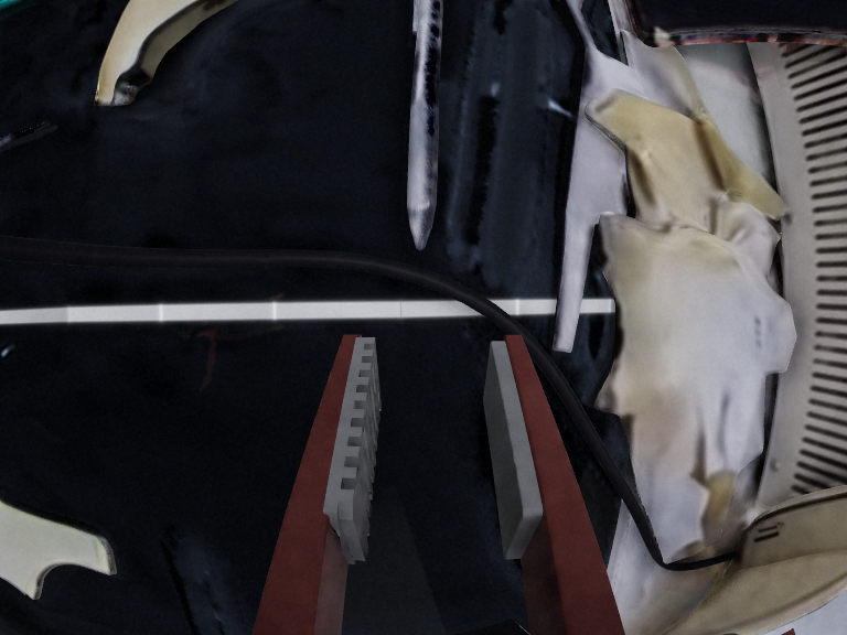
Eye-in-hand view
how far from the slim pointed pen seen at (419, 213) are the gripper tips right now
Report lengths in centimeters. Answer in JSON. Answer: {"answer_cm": 6.5}
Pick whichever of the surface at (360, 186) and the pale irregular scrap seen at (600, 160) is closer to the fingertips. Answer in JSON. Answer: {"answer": "surface at (360, 186)"}
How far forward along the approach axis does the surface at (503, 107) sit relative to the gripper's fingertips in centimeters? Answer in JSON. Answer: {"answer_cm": 10.5}
